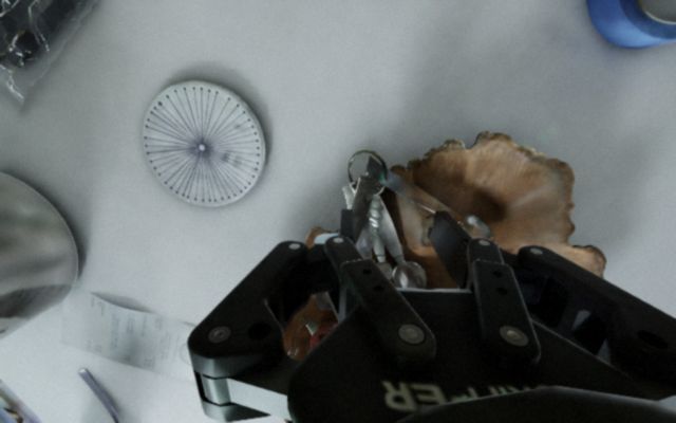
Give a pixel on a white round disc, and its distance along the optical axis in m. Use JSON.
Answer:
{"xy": [181, 130], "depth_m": 0.236}

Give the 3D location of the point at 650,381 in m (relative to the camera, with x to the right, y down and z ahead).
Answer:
(0.080, 0.043, 0.073)

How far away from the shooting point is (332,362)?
2.72 inches

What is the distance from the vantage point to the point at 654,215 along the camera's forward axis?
0.244 m

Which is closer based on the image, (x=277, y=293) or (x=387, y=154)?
(x=277, y=293)

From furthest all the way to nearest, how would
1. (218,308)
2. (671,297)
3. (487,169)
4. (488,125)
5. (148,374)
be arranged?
(148,374) → (671,297) → (488,125) → (487,169) → (218,308)

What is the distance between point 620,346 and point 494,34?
8.66 inches

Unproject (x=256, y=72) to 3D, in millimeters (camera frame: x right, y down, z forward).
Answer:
(-66, -111, 229)

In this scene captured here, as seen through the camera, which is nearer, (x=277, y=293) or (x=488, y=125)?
(x=277, y=293)

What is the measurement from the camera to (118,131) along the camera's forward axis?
24.8 centimetres

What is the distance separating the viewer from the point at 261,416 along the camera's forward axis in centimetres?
8.0

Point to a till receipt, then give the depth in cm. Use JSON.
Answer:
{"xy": [136, 330], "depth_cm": 30.5}

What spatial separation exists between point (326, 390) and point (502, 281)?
63 millimetres

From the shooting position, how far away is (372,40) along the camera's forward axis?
0.218 metres

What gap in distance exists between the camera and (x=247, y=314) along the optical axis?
81 mm

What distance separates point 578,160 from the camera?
0.235 meters

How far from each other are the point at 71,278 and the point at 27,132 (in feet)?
0.453

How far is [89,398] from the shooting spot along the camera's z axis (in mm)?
342

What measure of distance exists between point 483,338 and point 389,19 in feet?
0.739
